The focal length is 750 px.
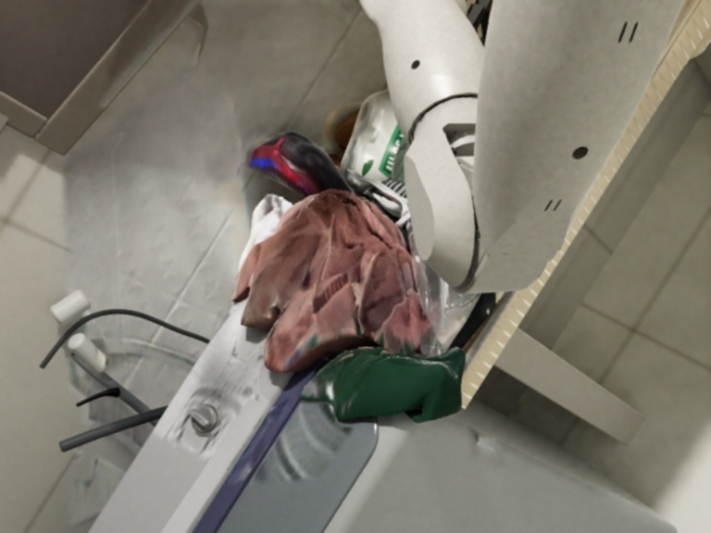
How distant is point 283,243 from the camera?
1.07 metres

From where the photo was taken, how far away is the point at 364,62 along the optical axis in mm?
1321

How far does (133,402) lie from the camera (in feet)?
4.09

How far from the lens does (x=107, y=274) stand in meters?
1.20

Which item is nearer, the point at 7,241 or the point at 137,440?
the point at 7,241

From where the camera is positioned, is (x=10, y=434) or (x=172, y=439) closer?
(x=172, y=439)

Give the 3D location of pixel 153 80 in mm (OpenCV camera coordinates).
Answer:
(-305, -281, 1124)

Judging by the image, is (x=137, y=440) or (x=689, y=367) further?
(x=689, y=367)

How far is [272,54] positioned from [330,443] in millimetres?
633

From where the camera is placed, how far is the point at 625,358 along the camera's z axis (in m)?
1.82

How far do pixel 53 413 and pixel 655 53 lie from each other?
1.10 meters

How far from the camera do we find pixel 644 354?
5.882ft

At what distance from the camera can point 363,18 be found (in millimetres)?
1288

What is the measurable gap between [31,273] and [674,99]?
1547mm

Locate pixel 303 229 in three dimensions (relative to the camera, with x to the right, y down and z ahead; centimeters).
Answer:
(-7.4, -5.3, 105.5)

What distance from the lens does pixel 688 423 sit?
1.66m

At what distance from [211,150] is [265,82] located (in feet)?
0.47
